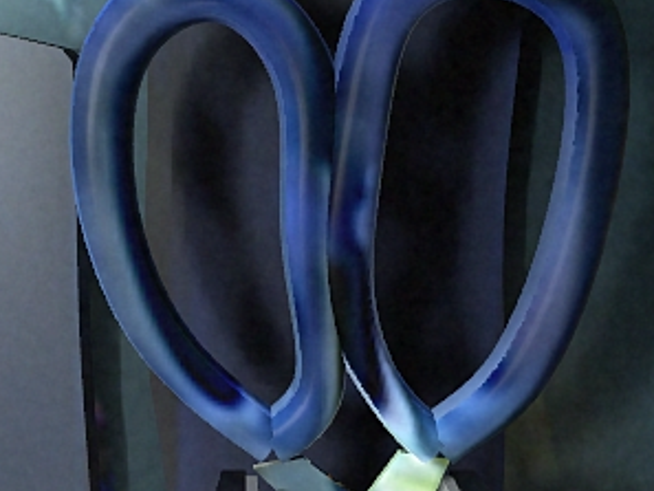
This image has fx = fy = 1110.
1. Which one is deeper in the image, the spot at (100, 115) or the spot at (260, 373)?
the spot at (260, 373)
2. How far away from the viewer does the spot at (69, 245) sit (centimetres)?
roughly 21.1cm
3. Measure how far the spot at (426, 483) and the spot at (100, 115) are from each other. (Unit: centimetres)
roughly 8.4cm
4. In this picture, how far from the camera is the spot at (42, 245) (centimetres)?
roughly 21.1cm
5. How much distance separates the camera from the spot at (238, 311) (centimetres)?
roughly 21.8cm
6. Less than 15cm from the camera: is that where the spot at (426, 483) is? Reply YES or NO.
NO
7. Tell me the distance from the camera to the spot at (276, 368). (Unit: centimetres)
roughly 22.0cm
